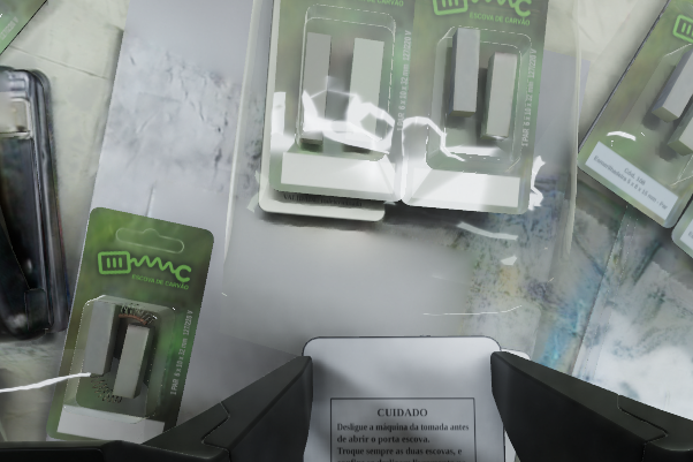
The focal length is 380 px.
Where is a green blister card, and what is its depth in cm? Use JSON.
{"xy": [127, 256], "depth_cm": 17.1}
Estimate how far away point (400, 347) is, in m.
0.105
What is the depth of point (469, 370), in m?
0.104
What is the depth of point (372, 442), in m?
0.104
